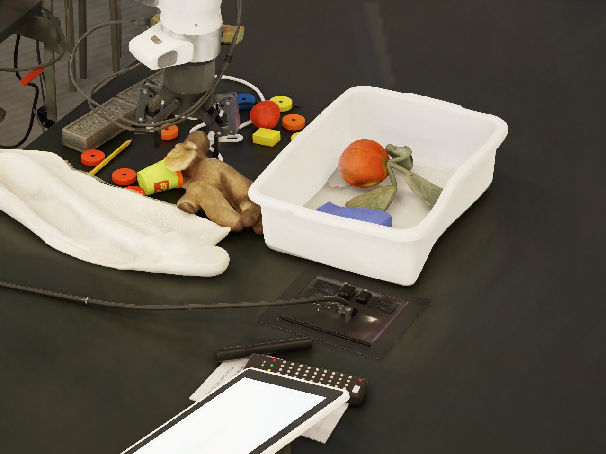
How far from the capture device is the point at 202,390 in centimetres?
318.3

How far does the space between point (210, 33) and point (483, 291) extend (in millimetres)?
537

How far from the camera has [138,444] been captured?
119.26 inches

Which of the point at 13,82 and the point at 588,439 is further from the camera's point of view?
the point at 13,82

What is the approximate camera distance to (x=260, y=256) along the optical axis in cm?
345.9

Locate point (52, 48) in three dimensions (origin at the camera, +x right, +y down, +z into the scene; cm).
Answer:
(-40.1, -28.6, 391.7)

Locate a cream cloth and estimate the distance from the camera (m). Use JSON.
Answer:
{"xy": [159, 245], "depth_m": 3.413}

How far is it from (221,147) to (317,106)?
197mm

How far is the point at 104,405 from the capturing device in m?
3.16

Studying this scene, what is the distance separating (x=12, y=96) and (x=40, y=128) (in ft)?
0.51

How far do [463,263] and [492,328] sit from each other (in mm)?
163

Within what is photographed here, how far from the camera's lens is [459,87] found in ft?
12.75

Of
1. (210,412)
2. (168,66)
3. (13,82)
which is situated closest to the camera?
(210,412)

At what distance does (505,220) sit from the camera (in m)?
3.55

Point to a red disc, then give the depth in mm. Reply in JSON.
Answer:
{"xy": [120, 175], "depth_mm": 3618}

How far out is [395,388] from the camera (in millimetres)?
3200

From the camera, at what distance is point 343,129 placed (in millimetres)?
3659

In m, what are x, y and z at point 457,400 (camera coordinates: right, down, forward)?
(0.201, 0.226, 3.181)

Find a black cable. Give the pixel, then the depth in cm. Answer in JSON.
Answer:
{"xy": [53, 293], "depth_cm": 335.7}
